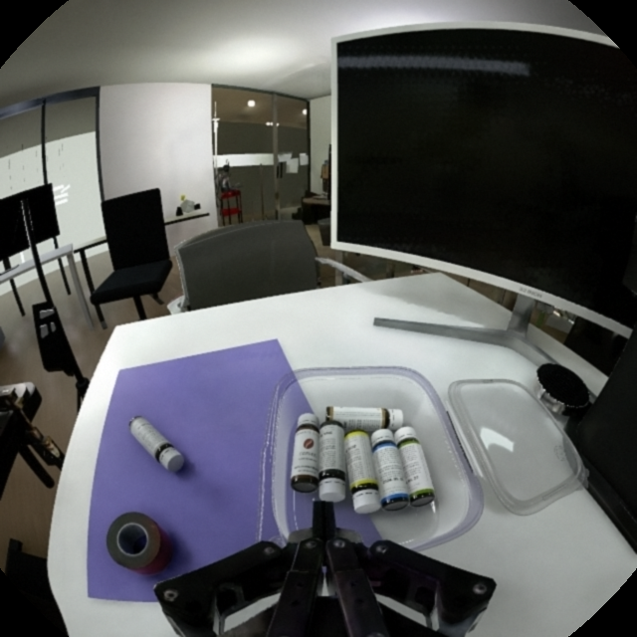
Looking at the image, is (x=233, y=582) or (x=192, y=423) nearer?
(x=233, y=582)

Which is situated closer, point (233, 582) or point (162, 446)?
point (233, 582)

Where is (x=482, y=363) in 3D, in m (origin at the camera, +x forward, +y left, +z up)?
(0.363, -0.244, -0.068)

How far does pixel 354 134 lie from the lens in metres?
0.401

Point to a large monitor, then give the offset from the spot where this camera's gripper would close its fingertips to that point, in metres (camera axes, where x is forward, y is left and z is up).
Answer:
[437, 125], offset (0.183, -0.175, 0.405)

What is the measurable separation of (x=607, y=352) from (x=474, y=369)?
1.539 meters

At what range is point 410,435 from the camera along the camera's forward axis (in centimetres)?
23.7

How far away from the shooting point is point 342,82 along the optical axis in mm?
362

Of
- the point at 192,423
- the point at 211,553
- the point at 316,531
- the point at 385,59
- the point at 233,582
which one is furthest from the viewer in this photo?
the point at 385,59

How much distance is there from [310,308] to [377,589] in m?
0.466

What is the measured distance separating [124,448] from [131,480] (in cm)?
4.6

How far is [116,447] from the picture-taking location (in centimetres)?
23.1

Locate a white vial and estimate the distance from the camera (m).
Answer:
(415, 469), 0.203 m

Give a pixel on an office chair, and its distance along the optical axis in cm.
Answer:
[135,219], 143.0 cm

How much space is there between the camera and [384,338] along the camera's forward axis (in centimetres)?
42.9

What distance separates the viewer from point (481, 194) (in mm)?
329

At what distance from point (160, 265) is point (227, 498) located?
1679 millimetres

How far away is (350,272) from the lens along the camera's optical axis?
895 mm

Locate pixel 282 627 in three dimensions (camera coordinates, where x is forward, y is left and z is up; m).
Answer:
(0.045, 0.011, -0.092)

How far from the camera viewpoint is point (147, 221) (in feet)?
4.812
